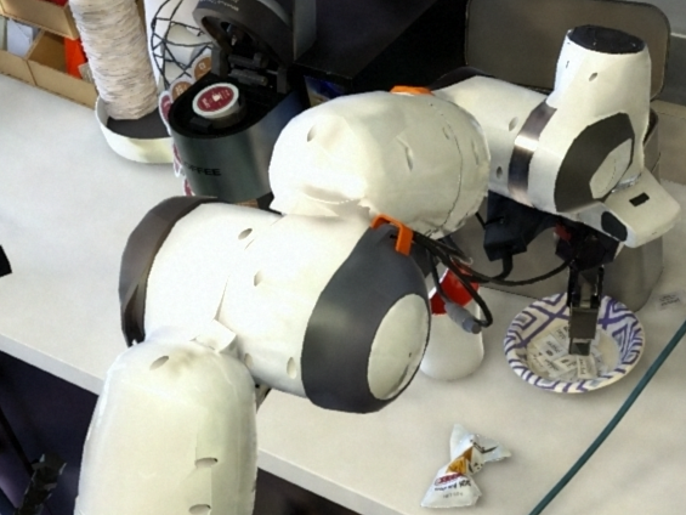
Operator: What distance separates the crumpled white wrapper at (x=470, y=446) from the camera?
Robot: 1.39 m
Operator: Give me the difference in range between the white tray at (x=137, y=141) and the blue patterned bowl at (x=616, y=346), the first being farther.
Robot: 0.39 m
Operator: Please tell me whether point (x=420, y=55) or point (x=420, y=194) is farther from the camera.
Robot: point (x=420, y=55)
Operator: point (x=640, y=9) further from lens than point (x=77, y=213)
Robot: no
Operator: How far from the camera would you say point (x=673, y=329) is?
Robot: 1.50 m
